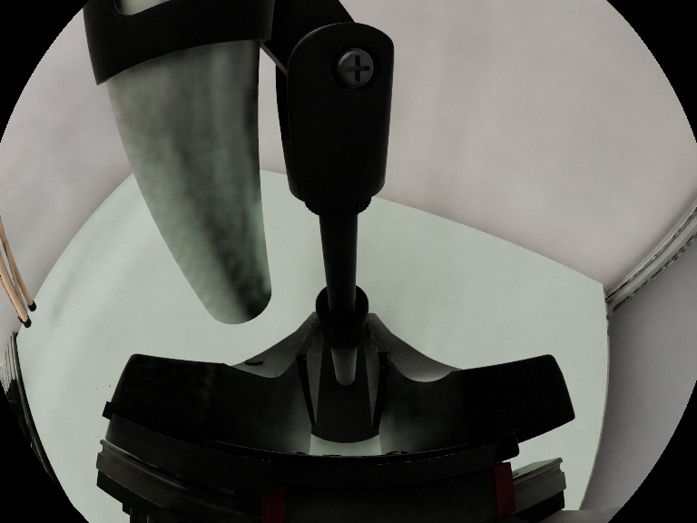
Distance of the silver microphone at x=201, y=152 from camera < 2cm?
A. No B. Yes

A. No

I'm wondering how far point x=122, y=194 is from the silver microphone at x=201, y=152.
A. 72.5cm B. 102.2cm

A. 72.5cm

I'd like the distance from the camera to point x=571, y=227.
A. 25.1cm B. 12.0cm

A. 25.1cm

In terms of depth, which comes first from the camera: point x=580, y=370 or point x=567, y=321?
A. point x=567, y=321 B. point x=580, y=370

B. point x=580, y=370

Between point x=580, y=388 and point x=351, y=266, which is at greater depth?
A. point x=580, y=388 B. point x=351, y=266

A. point x=580, y=388

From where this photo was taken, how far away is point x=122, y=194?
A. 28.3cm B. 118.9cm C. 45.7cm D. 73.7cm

C. 45.7cm

